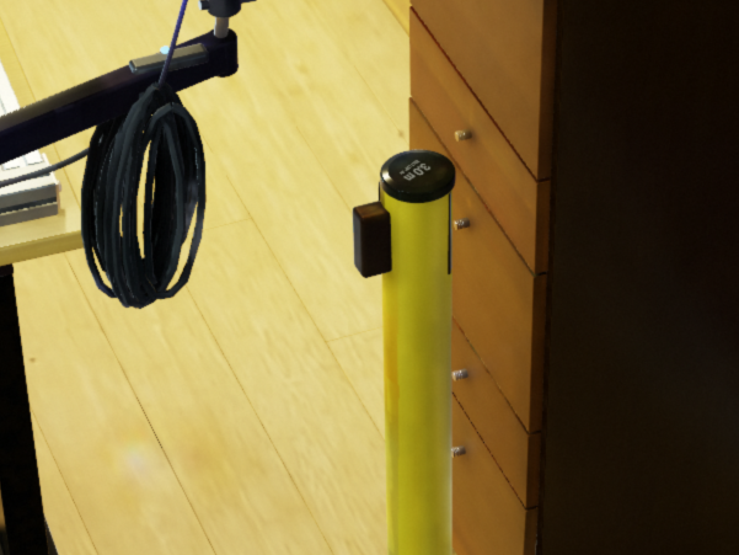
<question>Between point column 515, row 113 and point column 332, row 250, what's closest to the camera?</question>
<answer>point column 515, row 113</answer>
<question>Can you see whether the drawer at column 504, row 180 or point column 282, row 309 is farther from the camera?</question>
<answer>point column 282, row 309</answer>
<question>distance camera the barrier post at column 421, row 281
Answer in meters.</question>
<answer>2.44</answer>
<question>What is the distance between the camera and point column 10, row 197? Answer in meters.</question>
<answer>2.62</answer>
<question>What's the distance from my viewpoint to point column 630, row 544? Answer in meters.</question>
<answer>3.25</answer>
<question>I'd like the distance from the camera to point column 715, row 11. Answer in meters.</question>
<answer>2.79</answer>
